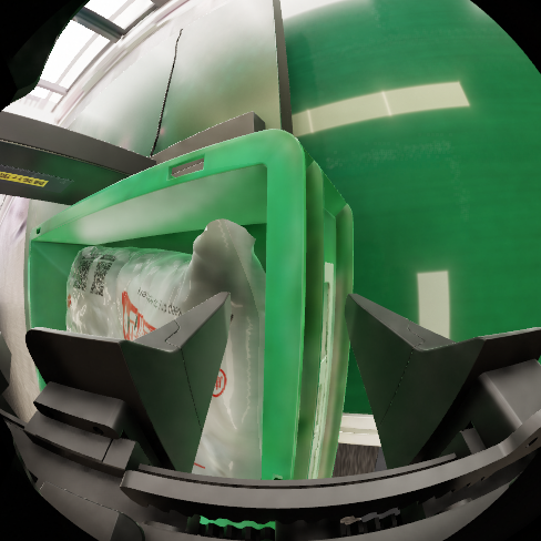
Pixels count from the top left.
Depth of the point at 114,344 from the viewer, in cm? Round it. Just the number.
4

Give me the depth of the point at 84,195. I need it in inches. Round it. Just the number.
12

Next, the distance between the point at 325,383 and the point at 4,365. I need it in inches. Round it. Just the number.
7

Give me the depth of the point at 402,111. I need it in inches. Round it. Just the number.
11

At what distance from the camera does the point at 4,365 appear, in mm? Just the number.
30

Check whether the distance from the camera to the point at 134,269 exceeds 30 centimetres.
No.

